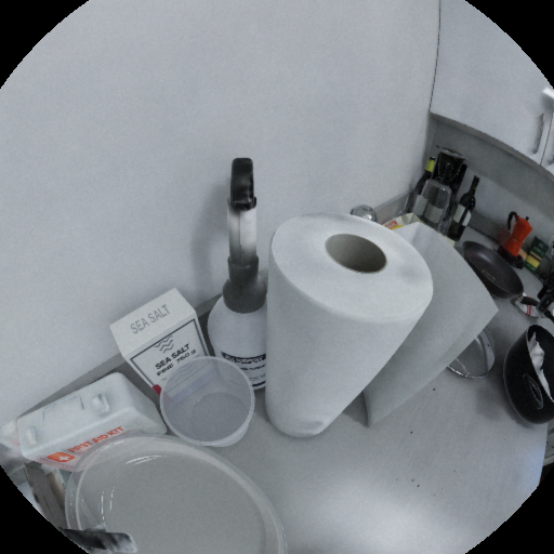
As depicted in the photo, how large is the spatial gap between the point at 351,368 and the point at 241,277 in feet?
0.44

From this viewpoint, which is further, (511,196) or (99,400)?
(511,196)

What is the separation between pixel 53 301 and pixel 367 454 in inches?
17.50

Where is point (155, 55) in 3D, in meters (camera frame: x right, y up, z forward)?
(-0.105, 0.191, 0.112)

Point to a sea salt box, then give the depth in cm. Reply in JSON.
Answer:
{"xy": [155, 352], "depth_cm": 21.2}

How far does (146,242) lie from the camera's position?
21.8cm

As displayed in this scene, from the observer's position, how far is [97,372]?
0.22 metres

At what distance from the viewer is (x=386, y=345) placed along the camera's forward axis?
113 mm

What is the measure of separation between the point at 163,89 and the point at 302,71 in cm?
19.2

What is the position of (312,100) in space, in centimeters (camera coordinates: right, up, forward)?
(5.1, 25.8, 26.5)

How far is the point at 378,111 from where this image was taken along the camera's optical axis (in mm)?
400

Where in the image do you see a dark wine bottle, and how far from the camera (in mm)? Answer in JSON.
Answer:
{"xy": [461, 224], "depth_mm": 737}

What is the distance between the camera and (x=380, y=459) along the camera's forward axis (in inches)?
9.64

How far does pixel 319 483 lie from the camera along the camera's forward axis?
0.735ft

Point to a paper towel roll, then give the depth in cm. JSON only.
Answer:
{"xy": [340, 338], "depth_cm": 11.0}

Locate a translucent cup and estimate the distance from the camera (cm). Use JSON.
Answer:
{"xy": [205, 393], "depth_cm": 31.4}

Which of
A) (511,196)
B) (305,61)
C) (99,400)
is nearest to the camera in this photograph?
(99,400)

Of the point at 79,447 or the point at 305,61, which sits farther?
the point at 305,61

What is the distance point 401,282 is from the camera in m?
0.12

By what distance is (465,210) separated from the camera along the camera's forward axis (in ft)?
2.28

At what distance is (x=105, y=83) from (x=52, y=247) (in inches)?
5.85
